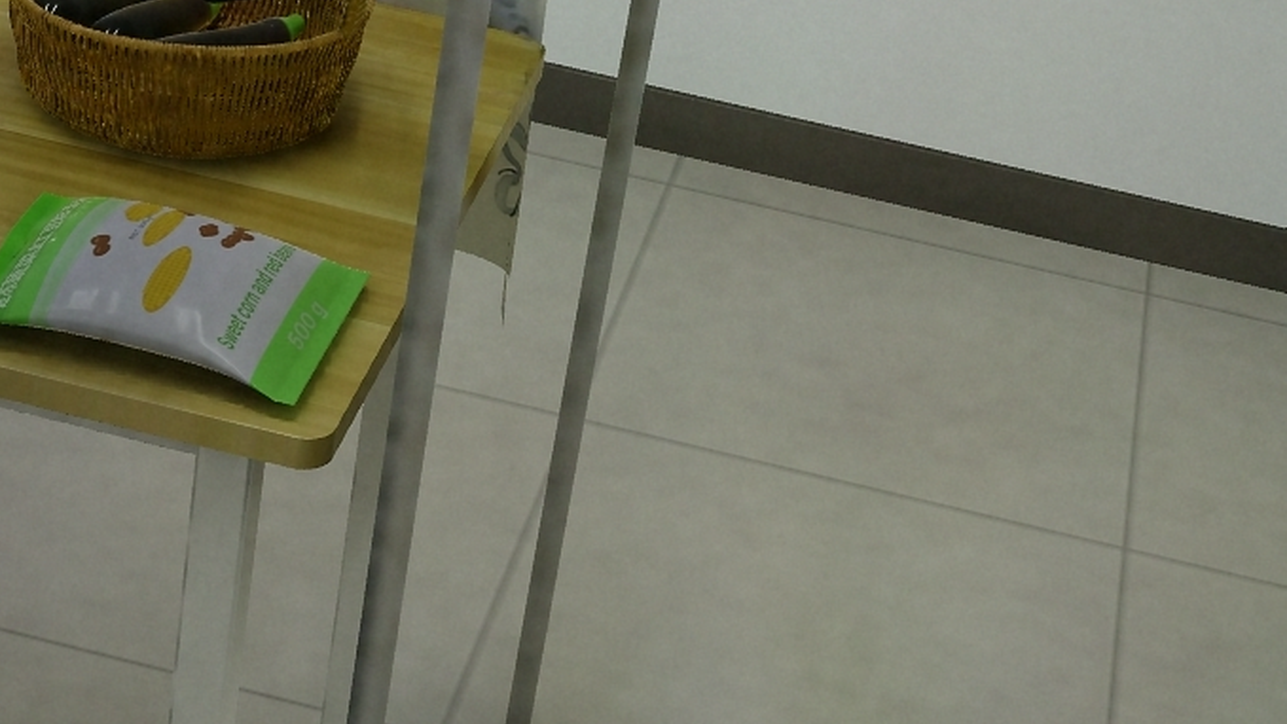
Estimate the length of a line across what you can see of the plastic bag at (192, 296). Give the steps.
Real size ≈ 21.4 cm
Endpoints: (0, 250), (336, 332)
Size in the image = sqrt((336 - 0)^2 + (332 - 250)^2) = 346 px
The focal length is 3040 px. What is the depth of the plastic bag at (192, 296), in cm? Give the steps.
Depth = focal length * real size / size in the image = 3040 * 21.4 / 346 = 188.0 cm
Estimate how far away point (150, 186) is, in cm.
198.8
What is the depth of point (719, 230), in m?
3.683
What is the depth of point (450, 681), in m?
2.824
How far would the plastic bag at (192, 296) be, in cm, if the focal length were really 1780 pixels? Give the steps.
Depth = focal length * real size / size in the image = 1780 * 21.4 / 346 = 110.1 cm
